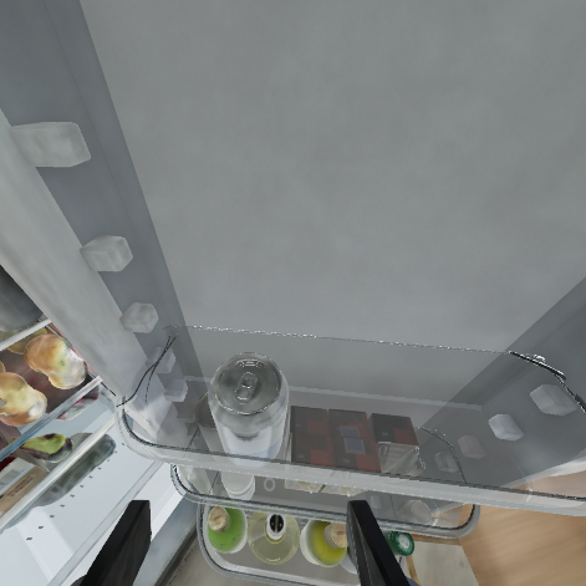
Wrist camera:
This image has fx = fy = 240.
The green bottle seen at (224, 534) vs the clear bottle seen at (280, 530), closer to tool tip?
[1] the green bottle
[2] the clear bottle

[2] the clear bottle

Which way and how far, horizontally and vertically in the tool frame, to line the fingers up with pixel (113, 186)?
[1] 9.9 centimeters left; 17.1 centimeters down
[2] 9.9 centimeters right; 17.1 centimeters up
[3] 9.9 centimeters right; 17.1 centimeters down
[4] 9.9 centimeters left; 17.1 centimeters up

[4] 9.9 centimeters left; 17.1 centimeters up

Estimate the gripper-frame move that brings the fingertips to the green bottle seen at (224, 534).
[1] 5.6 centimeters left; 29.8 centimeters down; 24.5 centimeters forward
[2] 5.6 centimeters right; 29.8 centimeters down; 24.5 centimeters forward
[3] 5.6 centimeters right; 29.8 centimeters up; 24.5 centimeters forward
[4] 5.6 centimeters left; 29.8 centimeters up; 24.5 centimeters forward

[1] 5.6 centimeters left; 29.8 centimeters down; 24.5 centimeters forward

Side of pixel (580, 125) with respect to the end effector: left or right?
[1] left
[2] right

[2] right

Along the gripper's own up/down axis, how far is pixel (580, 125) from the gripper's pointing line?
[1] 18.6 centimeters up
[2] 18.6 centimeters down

[1] 18.6 centimeters up

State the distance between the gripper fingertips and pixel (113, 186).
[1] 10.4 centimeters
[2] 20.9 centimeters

[2] 20.9 centimeters

